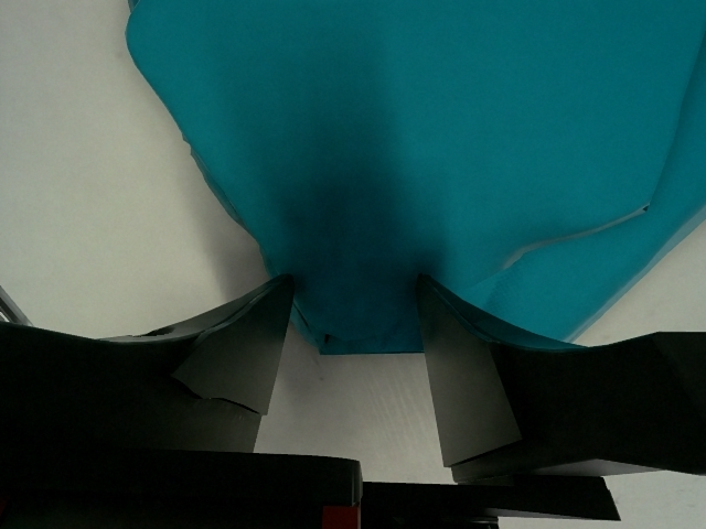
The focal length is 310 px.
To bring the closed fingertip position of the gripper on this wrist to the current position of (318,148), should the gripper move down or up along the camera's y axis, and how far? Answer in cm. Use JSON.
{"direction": "up", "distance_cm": 5.0}

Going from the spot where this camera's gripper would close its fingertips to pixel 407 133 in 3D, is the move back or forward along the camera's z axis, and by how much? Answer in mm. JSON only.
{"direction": "back", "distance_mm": 22}

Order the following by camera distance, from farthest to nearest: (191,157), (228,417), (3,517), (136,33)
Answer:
(191,157) → (136,33) → (228,417) → (3,517)

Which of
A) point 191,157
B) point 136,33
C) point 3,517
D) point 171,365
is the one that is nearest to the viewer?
point 3,517

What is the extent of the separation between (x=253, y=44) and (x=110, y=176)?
0.319 ft

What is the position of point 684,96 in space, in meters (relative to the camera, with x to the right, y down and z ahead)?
(0.126, -0.064, 0.117)

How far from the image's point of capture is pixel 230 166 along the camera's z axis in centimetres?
13.0

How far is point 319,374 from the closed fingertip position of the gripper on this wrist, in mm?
82

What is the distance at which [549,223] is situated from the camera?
13.4 cm

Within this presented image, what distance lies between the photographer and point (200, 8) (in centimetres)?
10.7

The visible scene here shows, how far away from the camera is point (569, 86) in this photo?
108 mm

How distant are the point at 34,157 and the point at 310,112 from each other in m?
0.139

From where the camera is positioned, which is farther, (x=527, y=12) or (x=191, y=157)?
(x=191, y=157)

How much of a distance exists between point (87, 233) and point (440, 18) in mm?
190

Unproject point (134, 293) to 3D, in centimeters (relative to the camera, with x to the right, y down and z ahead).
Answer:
(-12.4, 1.7, 17.4)

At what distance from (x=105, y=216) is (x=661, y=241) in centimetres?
26.7

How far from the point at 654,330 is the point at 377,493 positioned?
0.602 feet

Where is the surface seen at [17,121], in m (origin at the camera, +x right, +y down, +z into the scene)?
(-0.155, -0.066, 0.142)

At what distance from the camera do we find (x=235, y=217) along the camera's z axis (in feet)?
0.485

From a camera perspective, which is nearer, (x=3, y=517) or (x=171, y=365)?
(x=3, y=517)

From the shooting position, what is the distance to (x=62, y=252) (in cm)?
16.6

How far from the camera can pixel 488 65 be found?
0.106 meters

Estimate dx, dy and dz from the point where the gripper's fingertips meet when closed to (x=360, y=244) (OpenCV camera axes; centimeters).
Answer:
(0.3, -1.3, 0.0)

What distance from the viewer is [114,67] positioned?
0.429 feet

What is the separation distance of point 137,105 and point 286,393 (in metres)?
0.173

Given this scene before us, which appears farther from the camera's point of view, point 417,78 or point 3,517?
point 417,78

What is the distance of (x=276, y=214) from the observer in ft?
0.452
